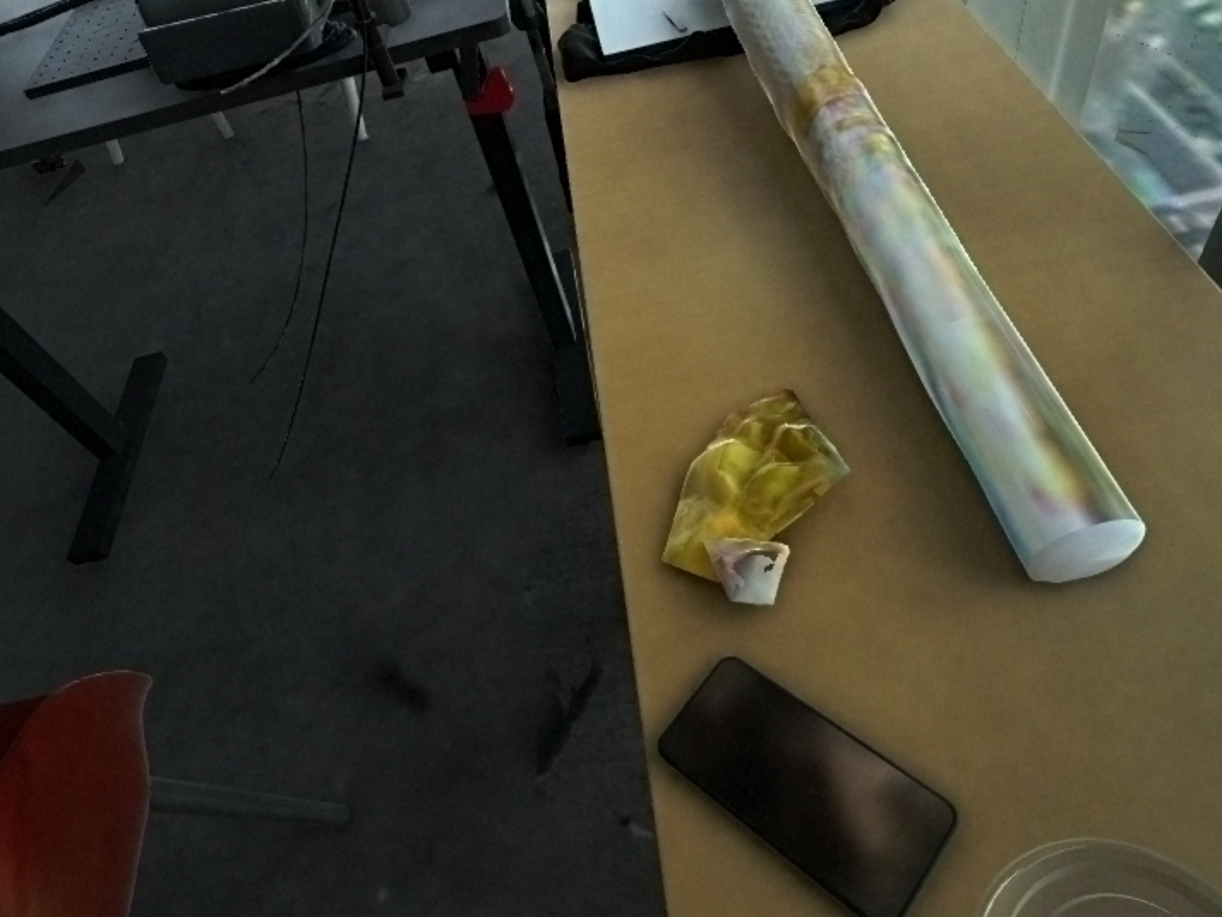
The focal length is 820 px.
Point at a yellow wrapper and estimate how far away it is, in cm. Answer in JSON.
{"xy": [751, 465], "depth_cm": 55.3}
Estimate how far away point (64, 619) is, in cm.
157.4
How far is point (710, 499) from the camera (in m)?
0.547
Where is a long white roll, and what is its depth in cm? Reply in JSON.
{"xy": [1046, 532], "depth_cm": 45.0}
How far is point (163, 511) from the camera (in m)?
1.702
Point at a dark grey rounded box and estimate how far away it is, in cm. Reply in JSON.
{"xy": [194, 47], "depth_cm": 94.4}
